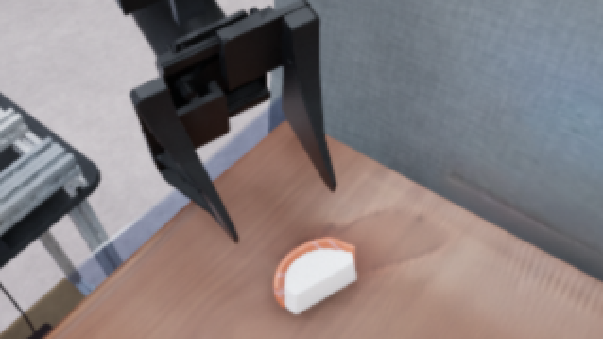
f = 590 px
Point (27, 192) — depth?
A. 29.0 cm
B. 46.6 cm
B
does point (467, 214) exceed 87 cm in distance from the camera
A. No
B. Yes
A
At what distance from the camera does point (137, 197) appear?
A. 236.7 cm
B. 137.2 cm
B
